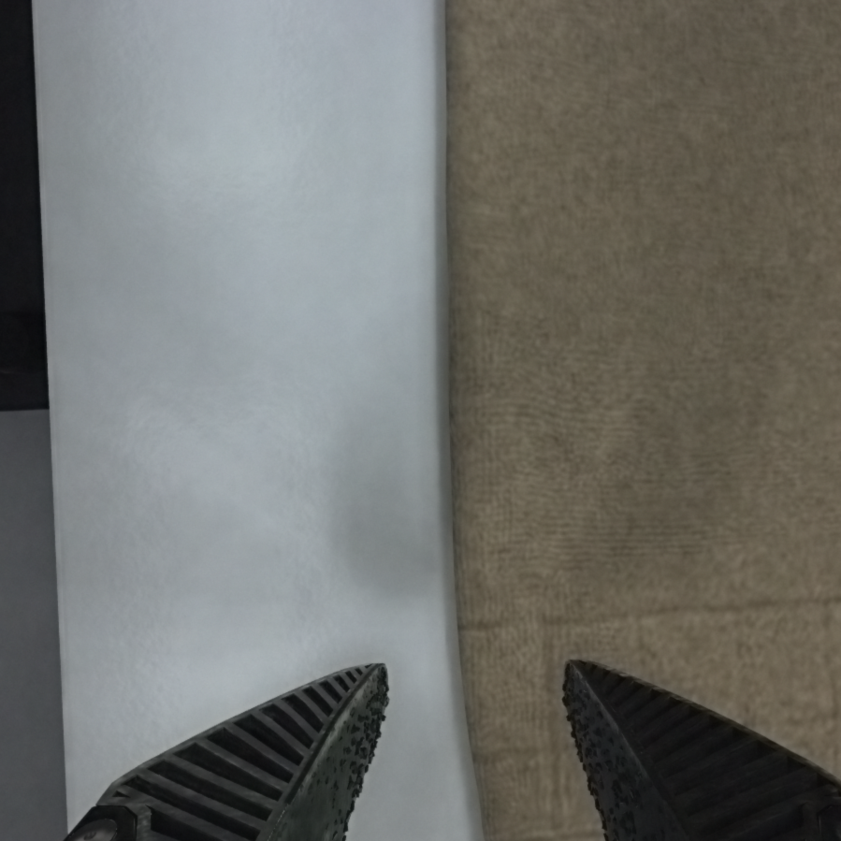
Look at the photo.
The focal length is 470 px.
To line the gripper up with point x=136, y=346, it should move 86 millimeters to the left and 78 millimeters up.
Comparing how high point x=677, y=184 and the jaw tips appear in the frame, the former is higher.
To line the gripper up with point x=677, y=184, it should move 58 millimeters to the right and 125 millimeters up.
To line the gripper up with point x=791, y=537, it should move 93 millimeters to the right and 23 millimeters up.
